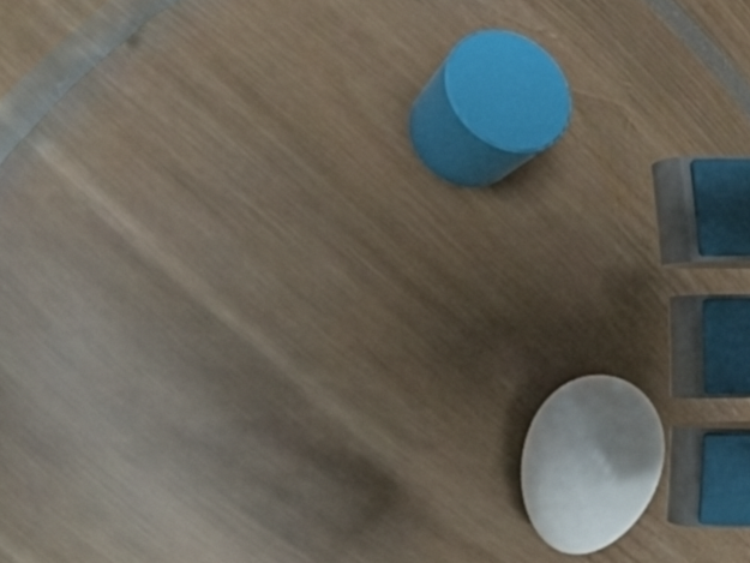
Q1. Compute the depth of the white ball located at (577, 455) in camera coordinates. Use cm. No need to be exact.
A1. 17 cm

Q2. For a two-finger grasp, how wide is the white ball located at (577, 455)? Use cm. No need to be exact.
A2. 4 cm

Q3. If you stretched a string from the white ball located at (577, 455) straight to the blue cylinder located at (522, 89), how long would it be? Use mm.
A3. 113 mm

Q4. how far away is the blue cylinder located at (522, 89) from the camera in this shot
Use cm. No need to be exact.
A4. 17 cm

